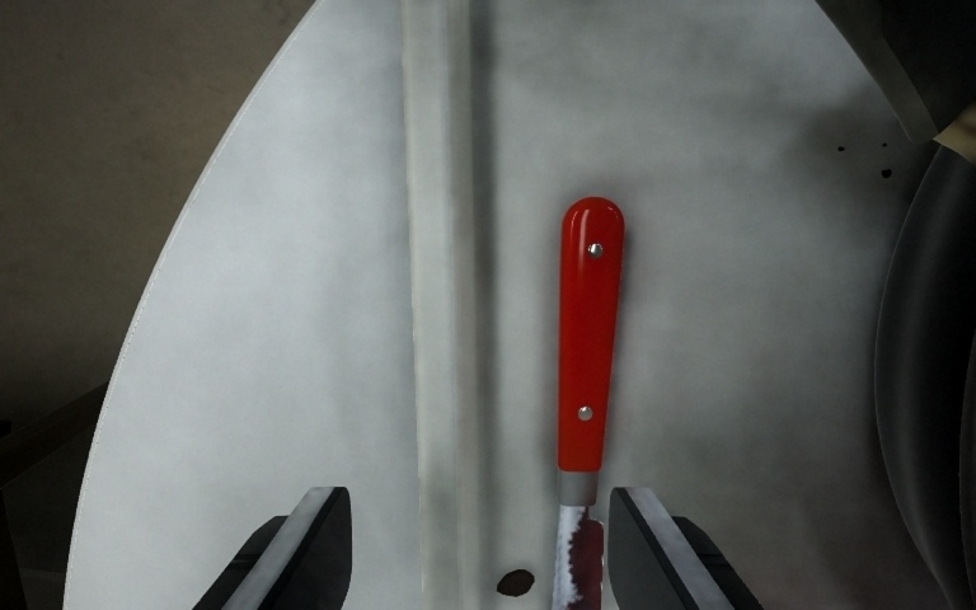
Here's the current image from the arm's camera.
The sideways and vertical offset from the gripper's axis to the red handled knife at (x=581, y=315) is 3.0 cm right and 3.7 cm up.
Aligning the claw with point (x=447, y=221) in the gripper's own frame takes 0.9 cm left and 6.4 cm up.
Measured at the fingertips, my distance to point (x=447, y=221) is 7.2 cm.
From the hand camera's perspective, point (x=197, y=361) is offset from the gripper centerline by 1.9 cm up.
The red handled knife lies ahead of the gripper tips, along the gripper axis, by 4.8 cm.
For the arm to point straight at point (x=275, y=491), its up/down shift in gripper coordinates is 2.9 cm down.
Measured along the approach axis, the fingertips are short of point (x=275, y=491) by 6.6 cm.
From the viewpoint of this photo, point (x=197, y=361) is 15.8 cm away.
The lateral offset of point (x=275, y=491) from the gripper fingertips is 7.5 cm left.
